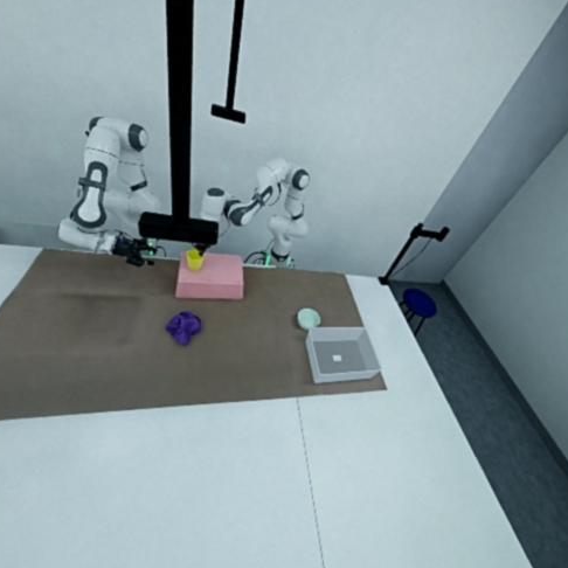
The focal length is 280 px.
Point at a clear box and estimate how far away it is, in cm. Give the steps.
Pixel: (331, 357)
Edge pixels: (308, 356), (374, 350)
Size in pixels = sqrt((374 - 308)**2 + (356 - 350)**2) = 66 px
Physical size ~ 33.7 cm
Distance from the camera = focal length * physical size / size in pixels = 280 * 33.7 / 66 = 143.0 cm
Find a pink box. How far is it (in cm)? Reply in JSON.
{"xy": [224, 284], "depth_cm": 140.0}
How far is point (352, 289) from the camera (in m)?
1.830
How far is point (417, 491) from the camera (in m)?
1.096
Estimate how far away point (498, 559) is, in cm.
102.0
